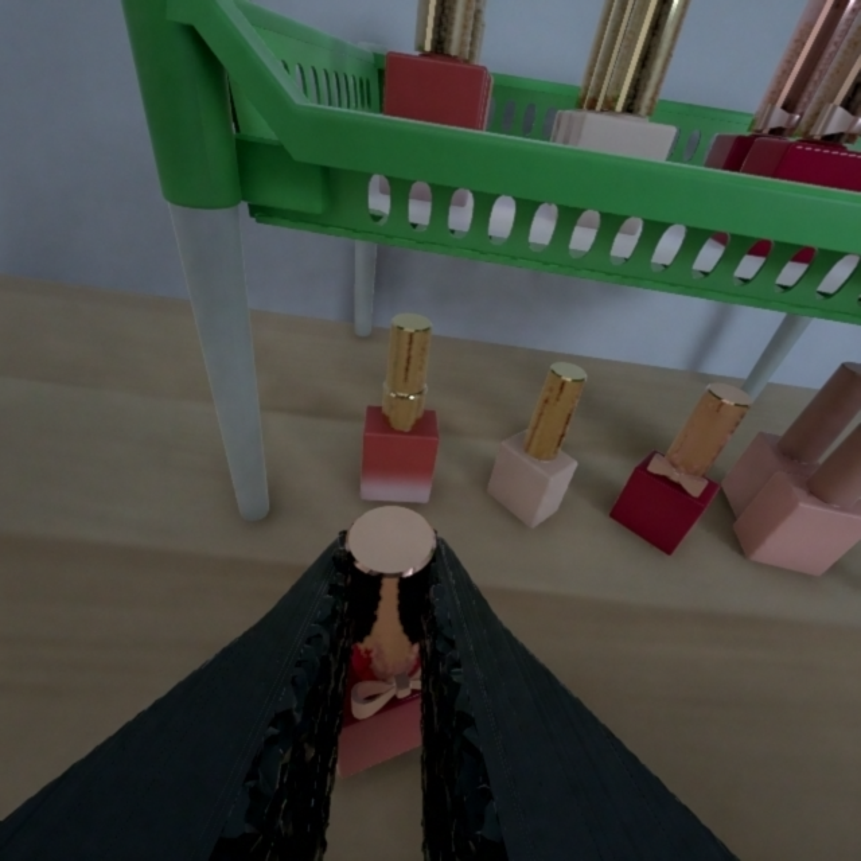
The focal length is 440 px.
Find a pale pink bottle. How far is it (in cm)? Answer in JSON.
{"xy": [536, 491], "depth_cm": 19.0}
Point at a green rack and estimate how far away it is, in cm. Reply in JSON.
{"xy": [276, 127], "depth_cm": 9.4}
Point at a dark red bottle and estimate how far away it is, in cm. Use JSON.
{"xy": [650, 502], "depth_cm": 19.4}
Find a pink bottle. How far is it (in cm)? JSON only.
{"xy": [787, 529], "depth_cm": 18.8}
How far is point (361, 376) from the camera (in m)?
0.288
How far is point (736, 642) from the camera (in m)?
0.169
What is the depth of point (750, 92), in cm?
25.3
